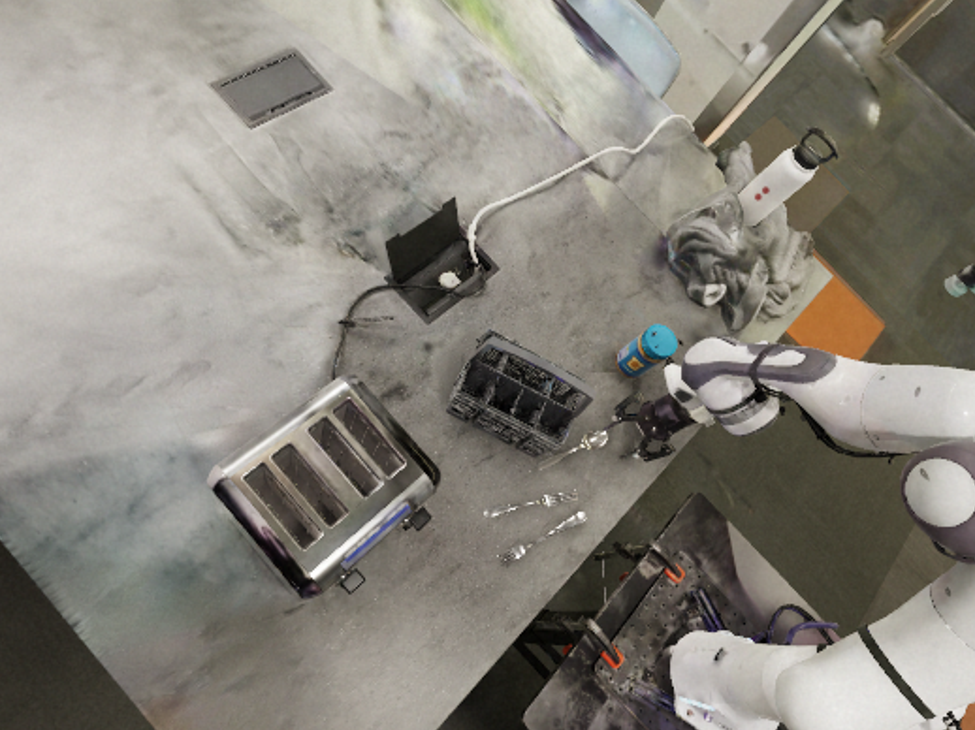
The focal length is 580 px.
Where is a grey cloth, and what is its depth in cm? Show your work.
Pixel: (735, 266)
Endpoints: (704, 200), (784, 317)
Size in pixels = sqrt((784 - 704)^2 + (317 - 200)^2) = 142 px
True size ≈ 35.9 cm
Distance from the camera = focal length * true size / size in pixels = 580 * 35.9 / 142 = 146.6 cm
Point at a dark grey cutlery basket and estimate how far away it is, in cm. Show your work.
Pixel: (550, 416)
Endpoints: (463, 367), (573, 424)
Size in pixels = sqrt((573 - 463)^2 + (424 - 367)^2) = 124 px
True size ≈ 23.2 cm
Distance from the camera = focal length * true size / size in pixels = 580 * 23.2 / 124 = 108.5 cm
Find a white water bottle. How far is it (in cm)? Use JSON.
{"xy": [776, 189], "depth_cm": 139.4}
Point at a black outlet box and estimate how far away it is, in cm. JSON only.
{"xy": [413, 254], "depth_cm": 120.4}
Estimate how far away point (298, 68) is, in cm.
130.3
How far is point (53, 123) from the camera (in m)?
1.11
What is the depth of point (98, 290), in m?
1.03
